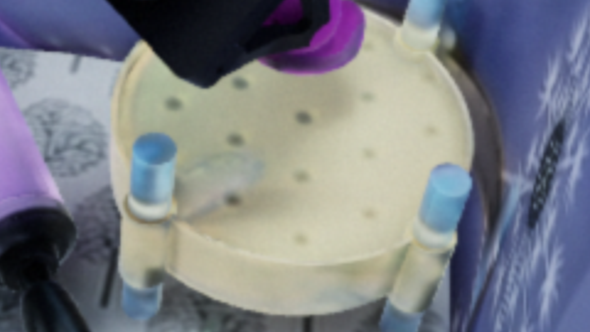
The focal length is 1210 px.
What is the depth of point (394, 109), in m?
0.542
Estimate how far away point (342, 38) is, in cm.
49.4
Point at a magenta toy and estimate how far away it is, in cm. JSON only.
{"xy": [345, 28], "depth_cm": 49.5}
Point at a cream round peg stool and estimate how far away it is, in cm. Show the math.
Position in the image: (313, 156)
Endpoints: (110, 184), (474, 153)
Apparent size = √((474 - 110)² + (184 - 153)²) = 365 px
True size ≈ 15.7 cm
Depth = focal length · true size / apparent size = 1210 · 15.7 / 365 = 52.0 cm
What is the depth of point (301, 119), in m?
0.529
